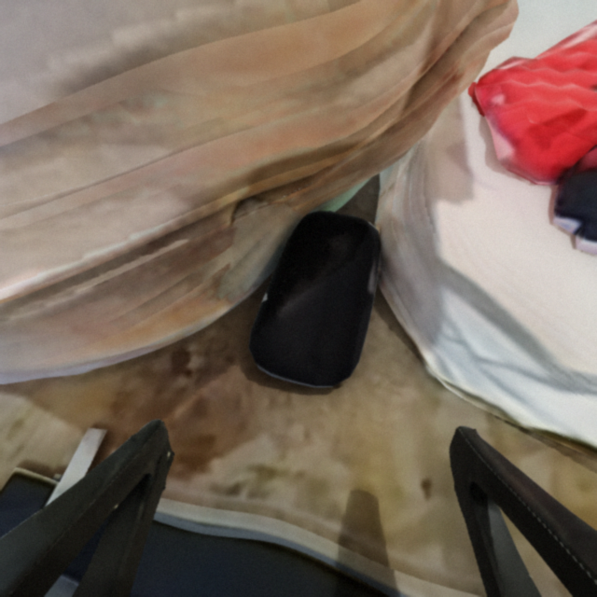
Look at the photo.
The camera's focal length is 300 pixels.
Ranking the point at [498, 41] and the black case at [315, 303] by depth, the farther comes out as the black case at [315, 303].
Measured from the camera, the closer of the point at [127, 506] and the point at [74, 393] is the point at [127, 506].
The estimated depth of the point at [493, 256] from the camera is 0.135 meters.
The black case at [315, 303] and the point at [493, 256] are 0.086 meters apart.
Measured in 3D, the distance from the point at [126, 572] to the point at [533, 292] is 0.169 meters.
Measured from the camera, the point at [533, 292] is 0.126 meters away.
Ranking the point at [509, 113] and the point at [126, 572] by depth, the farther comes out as the point at [509, 113].
